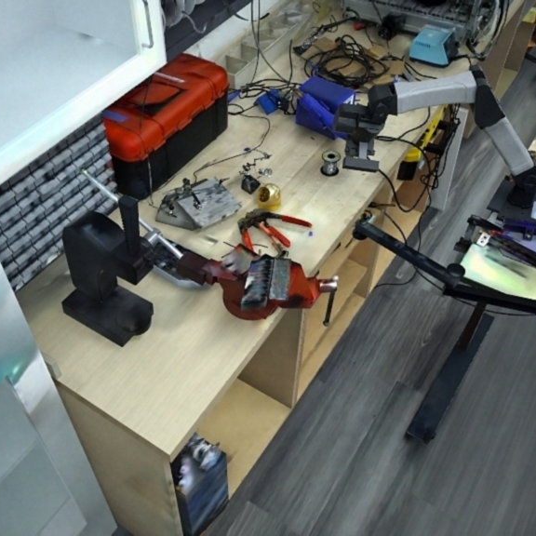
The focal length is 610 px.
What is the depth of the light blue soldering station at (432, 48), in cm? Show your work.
Real span: about 18.1 cm
Edges: (410, 46), (458, 51)
Span in the image = sqrt((458 - 410)^2 + (51 - 46)^2) = 48 px
Depth = focal length * real span / span in the image = 610 * 18.1 / 48 = 230.0 cm
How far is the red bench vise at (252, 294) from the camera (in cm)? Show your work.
Real span: about 17.1 cm
Edges: (245, 320), (266, 254)
Span in the image = sqrt((266 - 245)^2 + (320 - 254)^2) = 69 px
Depth = focal length * real span / span in the image = 610 * 17.1 / 69 = 151.2 cm
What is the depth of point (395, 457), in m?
2.203
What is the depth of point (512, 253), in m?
1.603
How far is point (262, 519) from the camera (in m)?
2.074
